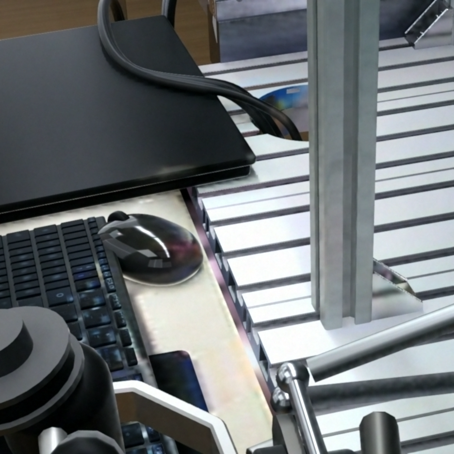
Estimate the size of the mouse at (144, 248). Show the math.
Real size: about 6.8 cm
Edge pixels: (101, 240), (203, 260)
Size in pixels = sqrt((203 - 101)^2 + (260 - 240)^2) = 104 px
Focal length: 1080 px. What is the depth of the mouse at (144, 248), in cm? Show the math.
Distance = focal length * real size / size in pixels = 1080 * 6.8 / 104 = 70.6 cm
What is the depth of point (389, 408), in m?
0.59
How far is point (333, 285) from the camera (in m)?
0.63
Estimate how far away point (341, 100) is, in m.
0.56
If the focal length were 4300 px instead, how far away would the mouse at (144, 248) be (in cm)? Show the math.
Distance = focal length * real size / size in pixels = 4300 * 6.8 / 104 = 281.2 cm
